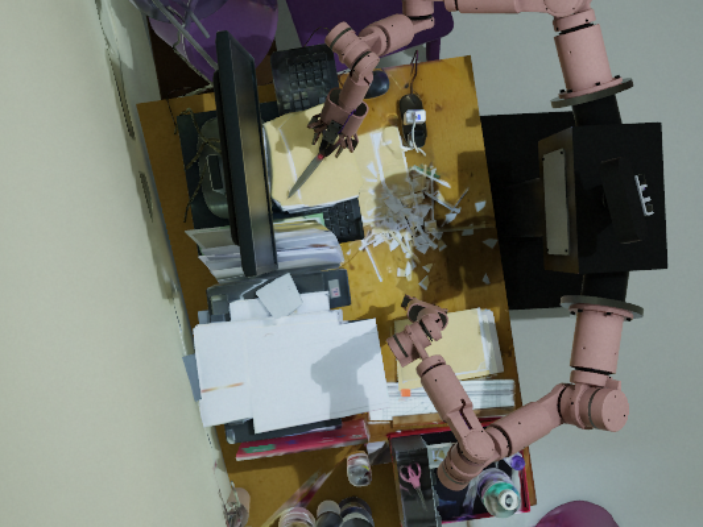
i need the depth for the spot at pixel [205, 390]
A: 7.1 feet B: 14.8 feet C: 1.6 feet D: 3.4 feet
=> A: 7.1 feet
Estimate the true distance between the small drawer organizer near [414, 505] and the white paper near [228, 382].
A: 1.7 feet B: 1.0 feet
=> A: 1.7 feet
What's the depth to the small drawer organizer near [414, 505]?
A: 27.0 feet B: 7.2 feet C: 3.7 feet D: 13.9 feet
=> B: 7.2 feet
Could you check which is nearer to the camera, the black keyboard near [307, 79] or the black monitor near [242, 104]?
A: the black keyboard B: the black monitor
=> B: the black monitor
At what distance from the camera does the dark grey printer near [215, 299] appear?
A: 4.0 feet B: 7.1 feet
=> B: 7.1 feet
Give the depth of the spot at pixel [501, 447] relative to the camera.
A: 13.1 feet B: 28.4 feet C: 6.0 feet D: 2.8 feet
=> C: 6.0 feet
